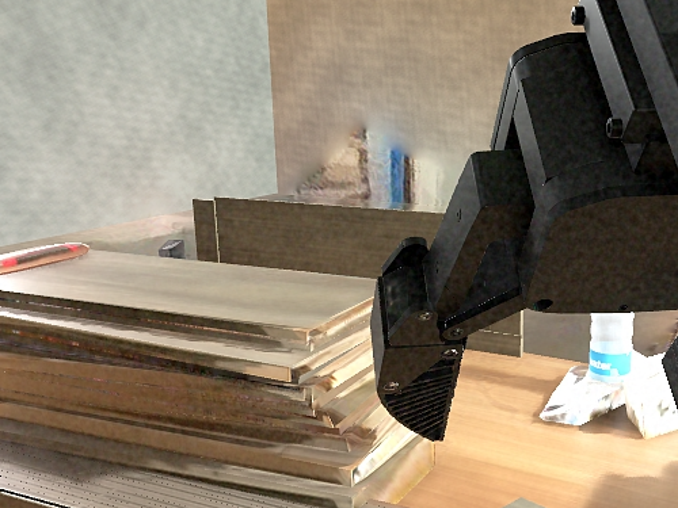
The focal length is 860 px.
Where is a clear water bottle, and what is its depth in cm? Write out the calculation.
Pixel: (605, 361)
Edge pixels: (589, 347), (631, 348)
Size in the image = √((631 − 589)² + (348 − 347)²) = 42 px
Physical size ≈ 6.3 cm
Depth = focal length × physical size ÷ size in the image = 860 × 6.3 ÷ 42 = 129.0 cm
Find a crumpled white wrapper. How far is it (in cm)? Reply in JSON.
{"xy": [567, 405], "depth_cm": 127.9}
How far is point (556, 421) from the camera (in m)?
1.287
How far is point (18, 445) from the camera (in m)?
1.140
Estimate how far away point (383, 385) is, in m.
0.273
